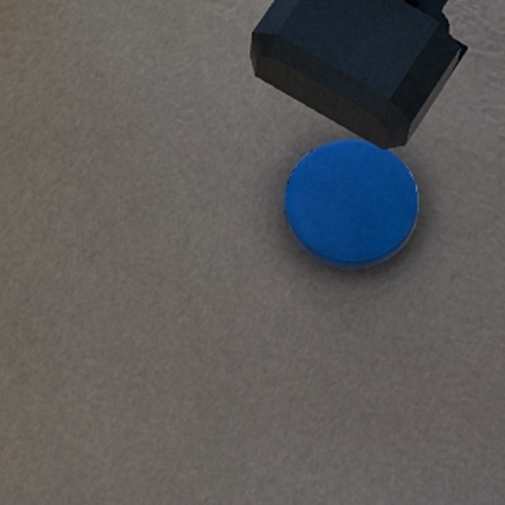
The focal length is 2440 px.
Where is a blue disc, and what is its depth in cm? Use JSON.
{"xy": [354, 189], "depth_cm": 97.7}
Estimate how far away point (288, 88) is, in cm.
82.7
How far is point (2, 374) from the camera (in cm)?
97.0
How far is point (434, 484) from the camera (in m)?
0.938
